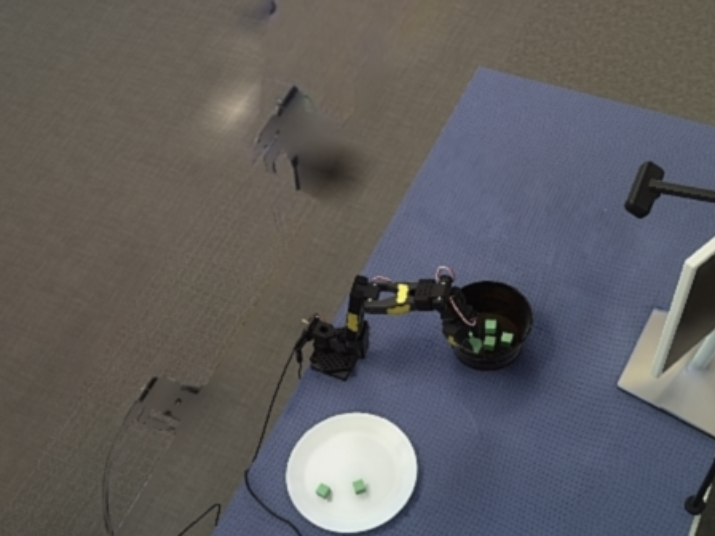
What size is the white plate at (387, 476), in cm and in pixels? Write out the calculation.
Physical size ≈ 24.7 cm
Edge pixels: (285, 472), (416, 472)
Apparent size = 416 − 285 = 131 px
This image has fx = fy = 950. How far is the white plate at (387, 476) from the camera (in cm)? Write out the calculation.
Distance = focal length × physical size ÷ apparent size = 950 × 24.7 ÷ 131 = 179.1 cm
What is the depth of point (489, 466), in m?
1.781
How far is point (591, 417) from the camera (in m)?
1.811
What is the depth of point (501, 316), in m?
1.938
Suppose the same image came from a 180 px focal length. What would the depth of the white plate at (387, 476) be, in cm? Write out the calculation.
Distance = focal length × physical size ÷ apparent size = 180 × 24.7 ÷ 131 = 33.9 cm
